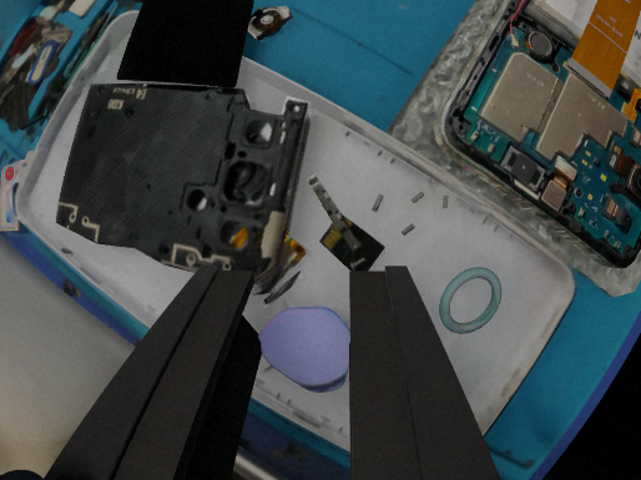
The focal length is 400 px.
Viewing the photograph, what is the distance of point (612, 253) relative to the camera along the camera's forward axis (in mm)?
92

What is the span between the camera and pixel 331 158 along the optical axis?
0.105 m

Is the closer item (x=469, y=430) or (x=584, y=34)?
(x=469, y=430)

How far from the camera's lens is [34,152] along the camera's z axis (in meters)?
0.106

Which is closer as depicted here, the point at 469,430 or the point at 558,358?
the point at 469,430

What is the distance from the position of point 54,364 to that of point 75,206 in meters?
0.045

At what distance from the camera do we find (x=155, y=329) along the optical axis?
0.063 metres

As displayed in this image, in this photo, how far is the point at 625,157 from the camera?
9.1 cm

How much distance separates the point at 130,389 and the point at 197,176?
0.061 meters

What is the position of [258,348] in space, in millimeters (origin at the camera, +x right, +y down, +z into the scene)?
(-14, 25, 87)

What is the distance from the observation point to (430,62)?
105 millimetres

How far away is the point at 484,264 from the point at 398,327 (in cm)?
5.2

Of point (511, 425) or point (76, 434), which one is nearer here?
point (76, 434)

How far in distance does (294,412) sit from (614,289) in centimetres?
10.4

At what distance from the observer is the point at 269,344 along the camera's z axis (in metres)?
0.090

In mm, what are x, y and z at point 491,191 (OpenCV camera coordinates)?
(46, -14, 100)

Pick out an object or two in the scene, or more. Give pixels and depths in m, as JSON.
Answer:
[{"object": "small black electronic component", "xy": [361, 253], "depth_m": 0.102}, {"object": "purple pry pick", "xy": [321, 365], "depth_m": 0.089}, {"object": "opened phone", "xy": [514, 117], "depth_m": 0.092}, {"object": "black phone midframe plate", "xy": [126, 161], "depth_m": 0.099}]

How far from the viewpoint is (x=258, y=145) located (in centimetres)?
9.6
